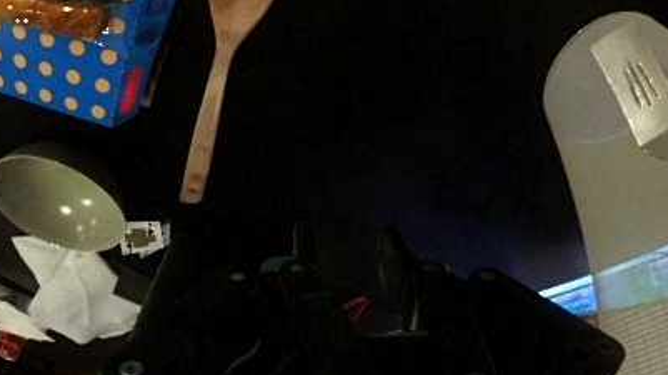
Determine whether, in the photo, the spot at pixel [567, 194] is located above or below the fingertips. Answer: Above
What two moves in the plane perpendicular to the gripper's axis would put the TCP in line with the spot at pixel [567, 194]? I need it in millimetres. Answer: 327 millimeters right and 64 millimeters down
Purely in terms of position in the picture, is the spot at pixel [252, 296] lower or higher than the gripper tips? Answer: Lower
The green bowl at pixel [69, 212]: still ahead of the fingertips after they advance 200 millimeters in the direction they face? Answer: Yes
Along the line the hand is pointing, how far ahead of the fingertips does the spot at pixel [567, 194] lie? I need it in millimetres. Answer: 243 millimeters
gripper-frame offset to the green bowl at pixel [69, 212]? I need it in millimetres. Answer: 290 millimeters left, 91 millimeters down and 269 millimeters forward
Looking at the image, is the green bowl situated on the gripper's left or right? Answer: Left
